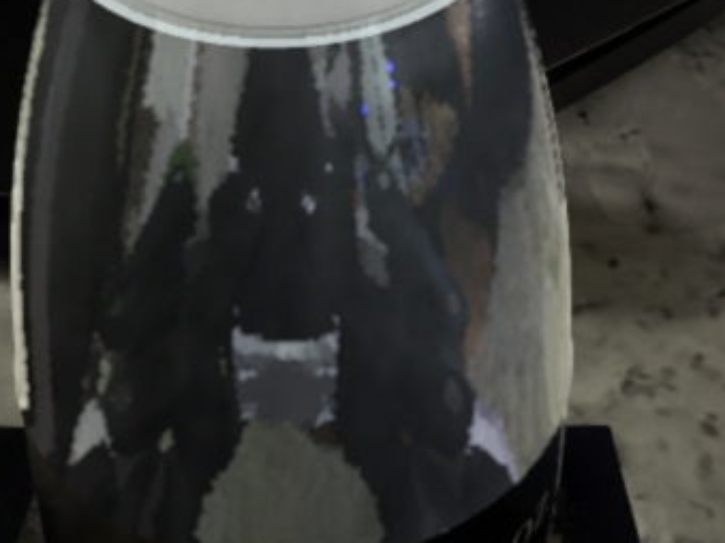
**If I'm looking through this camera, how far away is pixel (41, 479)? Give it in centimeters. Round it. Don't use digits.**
eighteen centimetres

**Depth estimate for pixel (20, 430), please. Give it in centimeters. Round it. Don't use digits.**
twenty centimetres

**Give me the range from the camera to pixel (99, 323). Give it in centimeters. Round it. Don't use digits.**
fifteen centimetres

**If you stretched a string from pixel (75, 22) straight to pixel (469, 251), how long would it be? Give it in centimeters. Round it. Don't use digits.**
three centimetres

